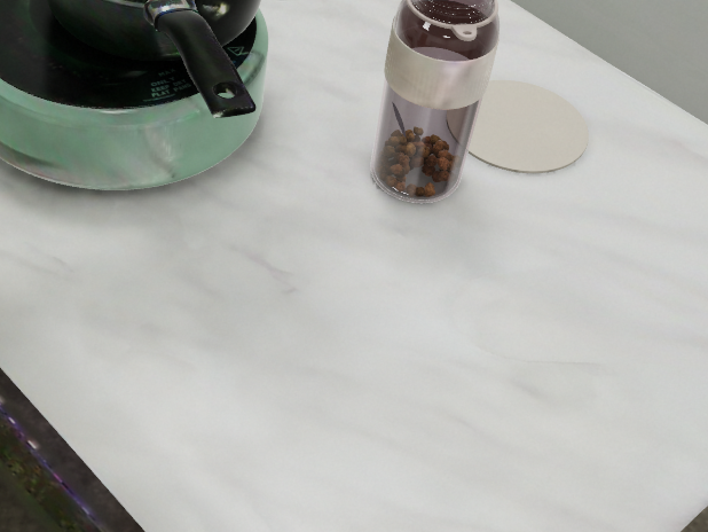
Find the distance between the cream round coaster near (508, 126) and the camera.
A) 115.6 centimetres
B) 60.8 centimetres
A) 115.6 centimetres
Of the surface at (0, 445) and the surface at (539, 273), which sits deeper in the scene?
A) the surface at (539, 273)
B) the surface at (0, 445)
B) the surface at (0, 445)
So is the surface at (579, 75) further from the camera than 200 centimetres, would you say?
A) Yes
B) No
B) No
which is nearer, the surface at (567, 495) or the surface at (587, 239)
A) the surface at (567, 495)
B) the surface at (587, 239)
A) the surface at (567, 495)
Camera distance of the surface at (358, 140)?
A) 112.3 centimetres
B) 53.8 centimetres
A) 112.3 centimetres
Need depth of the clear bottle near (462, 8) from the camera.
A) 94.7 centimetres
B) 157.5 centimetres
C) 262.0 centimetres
A) 94.7 centimetres
